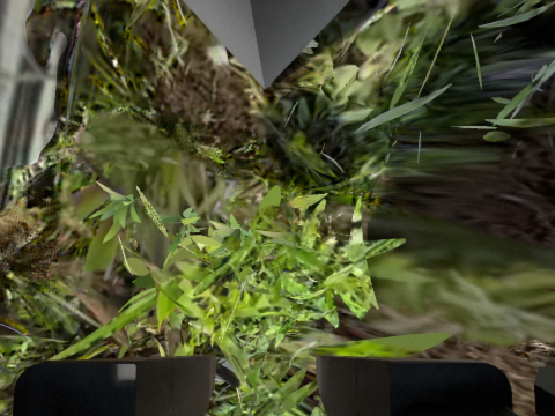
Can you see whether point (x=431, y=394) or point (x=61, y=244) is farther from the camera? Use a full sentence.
Out of point (x=431, y=394) and point (x=61, y=244), the one further from the camera is point (x=61, y=244).

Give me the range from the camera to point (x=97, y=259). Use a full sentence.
Looking through the camera, point (x=97, y=259) is about 22.9 cm away.

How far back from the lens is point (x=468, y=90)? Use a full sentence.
Looking through the camera, point (x=468, y=90) is about 18.0 cm away.

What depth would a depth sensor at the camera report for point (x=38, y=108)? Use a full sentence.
Seen from the camera, point (x=38, y=108) lies at a depth of 17.2 cm.

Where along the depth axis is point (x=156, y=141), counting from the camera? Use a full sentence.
Looking through the camera, point (x=156, y=141) is about 21.8 cm away.

